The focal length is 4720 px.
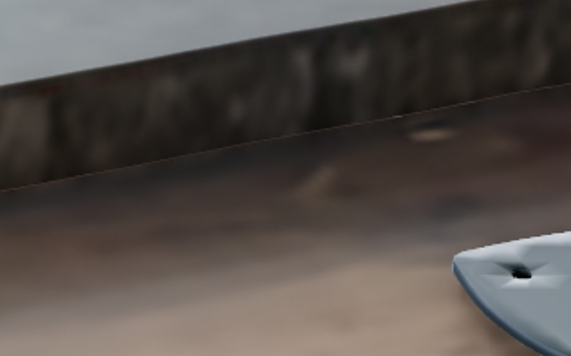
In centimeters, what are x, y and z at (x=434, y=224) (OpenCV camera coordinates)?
(1.7, 0.5, 52.4)

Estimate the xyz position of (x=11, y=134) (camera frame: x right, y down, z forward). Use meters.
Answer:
(-0.030, -0.005, 0.518)

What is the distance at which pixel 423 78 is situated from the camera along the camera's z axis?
537 millimetres

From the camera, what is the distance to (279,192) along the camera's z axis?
527mm

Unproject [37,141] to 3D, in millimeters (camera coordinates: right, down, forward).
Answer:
(-27, -4, 520)

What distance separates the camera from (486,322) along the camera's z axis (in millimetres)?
509

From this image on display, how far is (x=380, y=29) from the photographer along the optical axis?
53.1 cm

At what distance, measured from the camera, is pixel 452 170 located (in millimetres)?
533

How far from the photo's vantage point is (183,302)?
509 mm

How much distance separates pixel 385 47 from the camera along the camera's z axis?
533 mm

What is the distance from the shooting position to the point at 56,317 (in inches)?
19.90

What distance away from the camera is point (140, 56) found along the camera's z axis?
521 mm
